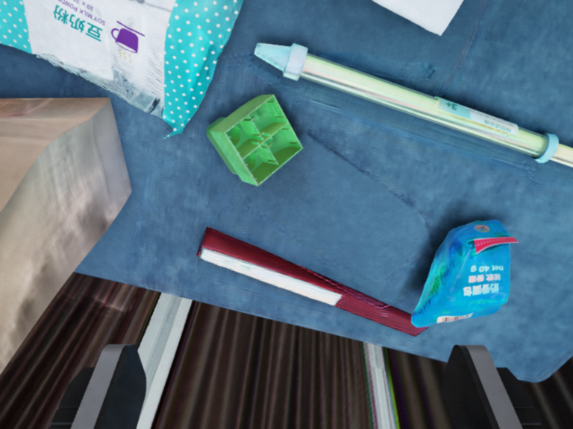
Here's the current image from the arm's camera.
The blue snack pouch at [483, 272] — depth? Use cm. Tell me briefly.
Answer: It's roughly 44.0 cm from the lens.
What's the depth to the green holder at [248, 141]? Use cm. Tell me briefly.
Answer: 43.4 cm, roughly.
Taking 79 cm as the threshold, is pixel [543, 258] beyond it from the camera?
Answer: no
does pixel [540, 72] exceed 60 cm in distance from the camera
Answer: no
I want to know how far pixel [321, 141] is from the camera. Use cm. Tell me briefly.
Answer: It's roughly 45.2 cm from the lens.
